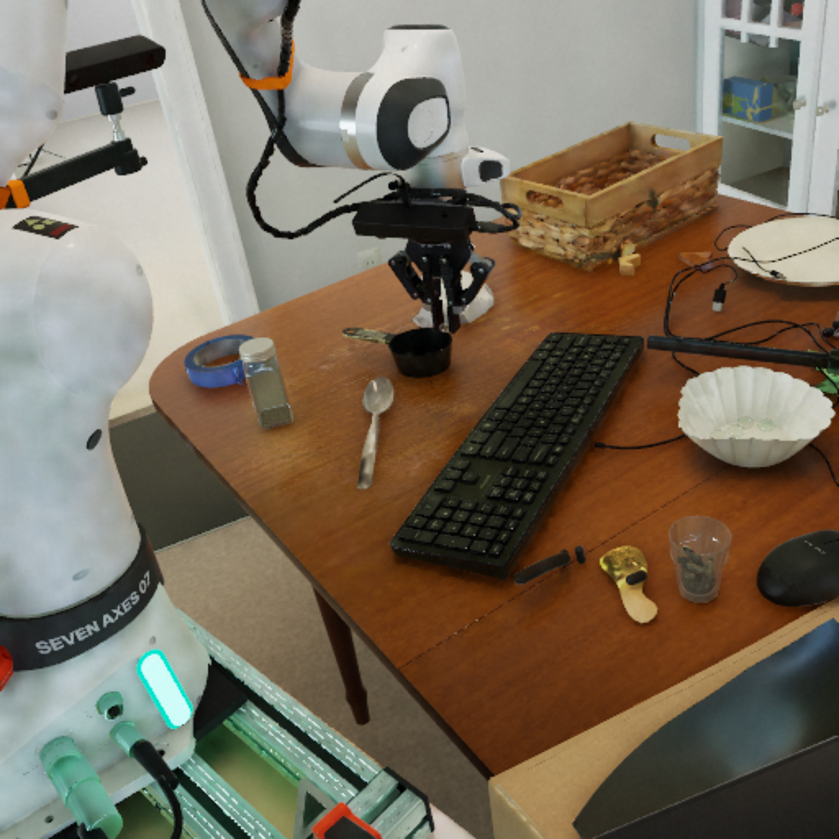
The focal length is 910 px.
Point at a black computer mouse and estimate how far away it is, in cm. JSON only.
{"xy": [815, 575], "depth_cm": 77.1}
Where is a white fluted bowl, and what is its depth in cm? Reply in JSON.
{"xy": [764, 394], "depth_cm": 100.3}
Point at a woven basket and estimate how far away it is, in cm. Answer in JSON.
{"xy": [659, 189], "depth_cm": 141.2}
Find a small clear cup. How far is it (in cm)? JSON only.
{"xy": [716, 544], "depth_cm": 80.0}
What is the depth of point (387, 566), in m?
0.90
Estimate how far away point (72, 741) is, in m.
0.61
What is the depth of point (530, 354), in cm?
120.9
